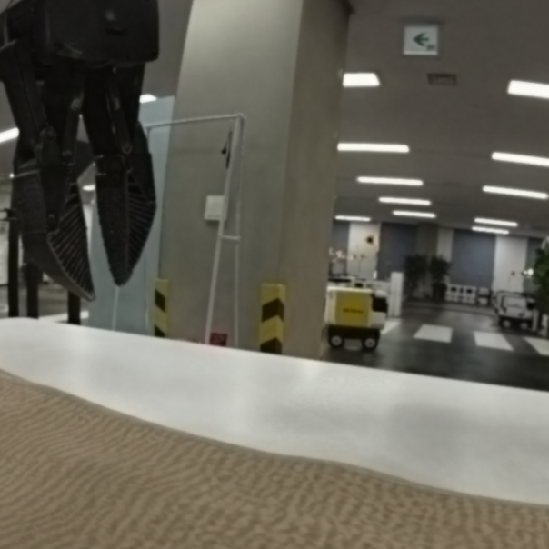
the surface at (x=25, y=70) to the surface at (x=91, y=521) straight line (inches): 7.9
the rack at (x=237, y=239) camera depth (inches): 80.4
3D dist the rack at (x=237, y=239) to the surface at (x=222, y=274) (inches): 10.8
